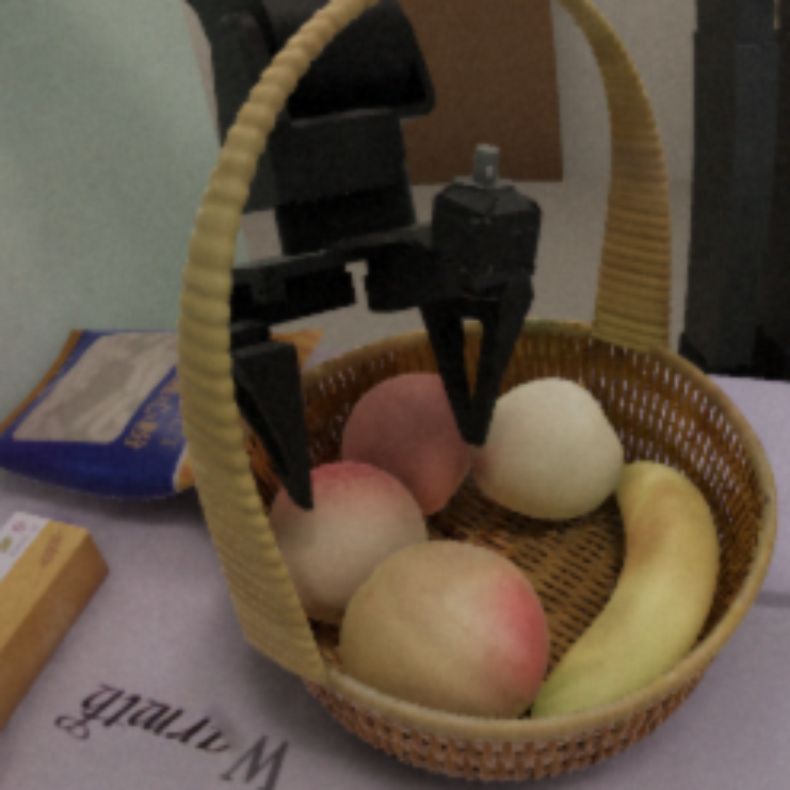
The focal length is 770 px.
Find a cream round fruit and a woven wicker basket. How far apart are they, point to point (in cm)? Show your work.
Cream round fruit: pixel (561, 452), depth ≈ 36.1 cm
Woven wicker basket: pixel (292, 638), depth ≈ 25.0 cm
Offset across the image ≈ 13.6 cm
Depth offset = 36.1 - 25.0 = 11.1 cm
Straight-line distance = √(offset across the image² + depth offset²) = √(13.6² + 11.1²) = 17.6 cm
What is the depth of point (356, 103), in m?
0.28
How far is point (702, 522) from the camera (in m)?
0.33
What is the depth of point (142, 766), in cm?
33.5
